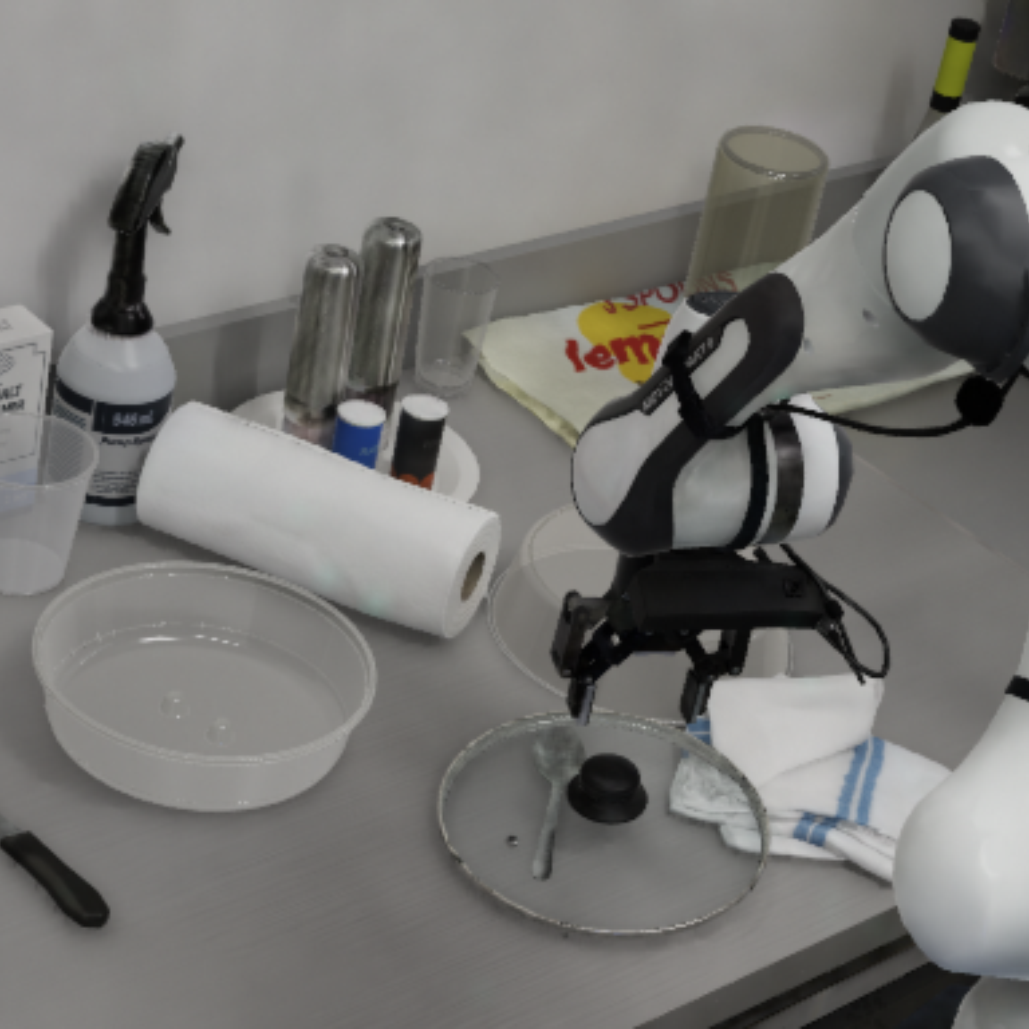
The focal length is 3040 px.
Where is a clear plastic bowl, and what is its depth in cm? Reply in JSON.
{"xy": [274, 716], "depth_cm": 230.8}
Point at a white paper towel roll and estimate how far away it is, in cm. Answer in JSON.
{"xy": [293, 537], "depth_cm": 241.4}
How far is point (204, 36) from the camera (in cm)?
246.2
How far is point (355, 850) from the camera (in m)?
2.192
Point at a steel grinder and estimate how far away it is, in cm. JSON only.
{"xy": [325, 280], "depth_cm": 249.1}
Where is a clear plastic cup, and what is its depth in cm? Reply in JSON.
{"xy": [30, 526], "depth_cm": 234.7}
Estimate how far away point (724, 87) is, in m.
2.933
